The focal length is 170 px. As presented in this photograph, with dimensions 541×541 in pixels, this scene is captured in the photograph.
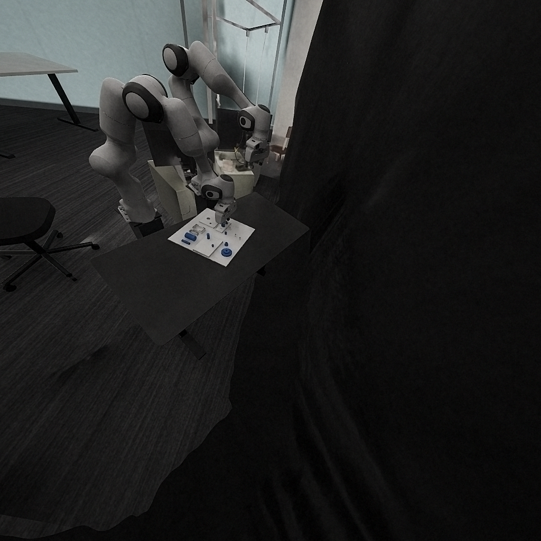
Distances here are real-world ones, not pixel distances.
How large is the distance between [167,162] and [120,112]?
4.106 feet

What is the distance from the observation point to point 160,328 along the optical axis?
2.401ft

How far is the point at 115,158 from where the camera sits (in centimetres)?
76.3

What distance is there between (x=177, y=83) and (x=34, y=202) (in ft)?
4.64

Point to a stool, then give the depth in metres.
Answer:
(38, 213), 1.253 metres

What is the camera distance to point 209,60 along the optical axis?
83.2 centimetres

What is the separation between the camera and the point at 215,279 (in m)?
0.92

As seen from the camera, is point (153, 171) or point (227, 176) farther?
point (153, 171)

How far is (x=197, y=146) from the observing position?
2.529 ft

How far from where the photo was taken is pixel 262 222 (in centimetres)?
128.5

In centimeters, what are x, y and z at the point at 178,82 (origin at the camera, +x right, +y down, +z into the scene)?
(-48.3, -99.3, 91.8)

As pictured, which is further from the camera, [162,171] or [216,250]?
[162,171]

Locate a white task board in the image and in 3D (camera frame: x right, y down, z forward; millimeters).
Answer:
(208, 226), at (-406, -288, 1138)

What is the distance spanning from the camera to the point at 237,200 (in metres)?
1.39

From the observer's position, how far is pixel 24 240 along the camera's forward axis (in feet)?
3.77

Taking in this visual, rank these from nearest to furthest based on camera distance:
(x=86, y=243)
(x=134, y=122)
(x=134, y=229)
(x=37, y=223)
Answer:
1. (x=134, y=122)
2. (x=134, y=229)
3. (x=37, y=223)
4. (x=86, y=243)

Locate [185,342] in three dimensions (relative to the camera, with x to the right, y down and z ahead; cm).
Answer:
(-66.1, 55.8, 135.8)

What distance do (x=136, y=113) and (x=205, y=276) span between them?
0.67 m

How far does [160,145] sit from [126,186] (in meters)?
1.06
